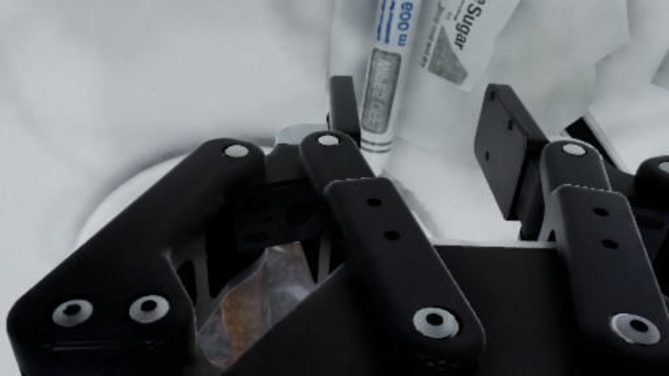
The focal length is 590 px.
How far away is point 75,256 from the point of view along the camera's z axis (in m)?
0.087

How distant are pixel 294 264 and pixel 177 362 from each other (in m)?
0.177

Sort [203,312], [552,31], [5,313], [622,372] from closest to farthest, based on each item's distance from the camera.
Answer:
[622,372], [203,312], [552,31], [5,313]

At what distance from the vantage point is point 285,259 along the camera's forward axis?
0.837 feet

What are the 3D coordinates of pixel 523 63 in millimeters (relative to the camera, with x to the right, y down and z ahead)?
(74, -49, 233)

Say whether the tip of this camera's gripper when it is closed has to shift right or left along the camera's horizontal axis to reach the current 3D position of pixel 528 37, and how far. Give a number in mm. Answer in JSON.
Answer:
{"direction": "right", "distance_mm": 52}

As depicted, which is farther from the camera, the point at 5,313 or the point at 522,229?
the point at 5,313

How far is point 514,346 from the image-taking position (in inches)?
3.14

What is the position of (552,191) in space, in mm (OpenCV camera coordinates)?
(41, 1, 111)

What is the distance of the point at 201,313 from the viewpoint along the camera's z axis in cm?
10.9

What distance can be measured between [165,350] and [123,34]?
18.7 centimetres

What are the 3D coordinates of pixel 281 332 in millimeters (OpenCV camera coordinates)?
(-7, 20, 80)

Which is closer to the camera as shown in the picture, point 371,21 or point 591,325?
point 591,325

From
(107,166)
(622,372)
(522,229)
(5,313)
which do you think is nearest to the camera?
(622,372)

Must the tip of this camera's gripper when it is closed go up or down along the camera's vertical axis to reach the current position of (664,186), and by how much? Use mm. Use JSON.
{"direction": "down", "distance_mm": 22}

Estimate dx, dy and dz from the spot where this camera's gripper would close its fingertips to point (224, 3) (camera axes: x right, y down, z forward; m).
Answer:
(-0.065, -0.049, 0.058)

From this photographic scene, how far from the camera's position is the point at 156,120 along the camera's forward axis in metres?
0.252

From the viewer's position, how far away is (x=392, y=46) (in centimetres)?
22.0

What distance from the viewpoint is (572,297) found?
0.083 meters

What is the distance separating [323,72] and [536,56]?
84 millimetres

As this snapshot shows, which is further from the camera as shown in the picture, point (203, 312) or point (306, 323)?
point (203, 312)

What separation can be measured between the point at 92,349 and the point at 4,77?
208 mm

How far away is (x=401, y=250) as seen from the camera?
86 mm

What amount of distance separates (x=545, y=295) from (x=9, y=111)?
238 millimetres

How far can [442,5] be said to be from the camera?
8.74 inches

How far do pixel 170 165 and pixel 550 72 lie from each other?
0.160 meters

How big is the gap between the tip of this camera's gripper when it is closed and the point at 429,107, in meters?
0.079
